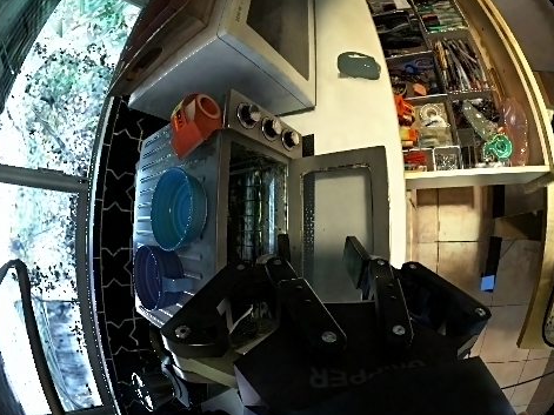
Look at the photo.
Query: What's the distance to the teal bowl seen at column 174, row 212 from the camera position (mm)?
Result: 358
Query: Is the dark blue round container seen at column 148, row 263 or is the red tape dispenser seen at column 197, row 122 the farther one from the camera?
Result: dark blue round container
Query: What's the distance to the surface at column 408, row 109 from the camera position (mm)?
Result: 516
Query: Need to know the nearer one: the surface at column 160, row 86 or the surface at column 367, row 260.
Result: surface at column 367, row 260
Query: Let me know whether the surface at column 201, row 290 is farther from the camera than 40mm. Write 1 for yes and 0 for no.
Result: 1
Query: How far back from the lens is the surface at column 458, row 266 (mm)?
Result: 989
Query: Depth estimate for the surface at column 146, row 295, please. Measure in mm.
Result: 349
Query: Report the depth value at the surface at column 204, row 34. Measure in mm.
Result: 307
